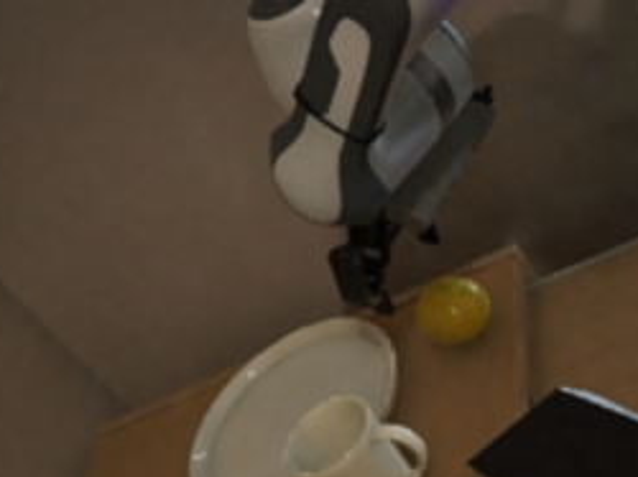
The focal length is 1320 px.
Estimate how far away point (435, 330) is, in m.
1.285
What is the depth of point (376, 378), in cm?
135.7
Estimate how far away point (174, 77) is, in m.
1.406
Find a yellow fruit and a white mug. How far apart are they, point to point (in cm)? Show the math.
Yellow fruit: pixel (445, 304), depth ≈ 127.4 cm
White mug: pixel (343, 475), depth ≈ 115.9 cm
Gap across the image ≈ 18.7 cm
Depth gap = 127.4 - 115.9 = 11.5 cm
Straight-line distance = √(gap across the image² + depth gap²) = √(18.7² + 11.5²) = 22.0 cm
